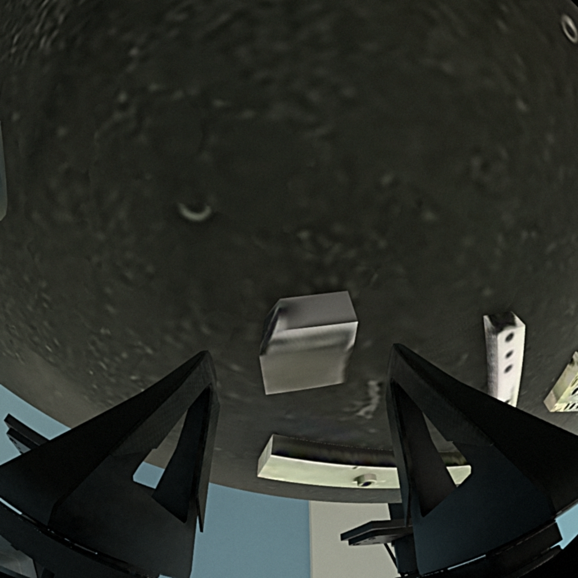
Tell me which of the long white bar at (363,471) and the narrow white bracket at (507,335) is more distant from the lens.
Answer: long white bar
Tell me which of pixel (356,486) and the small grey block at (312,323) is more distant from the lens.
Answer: pixel (356,486)
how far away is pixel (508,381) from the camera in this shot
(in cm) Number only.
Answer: 12
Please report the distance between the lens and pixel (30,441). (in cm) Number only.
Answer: 19
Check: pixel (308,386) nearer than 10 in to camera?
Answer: yes
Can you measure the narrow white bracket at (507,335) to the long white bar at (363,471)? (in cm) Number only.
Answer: 12
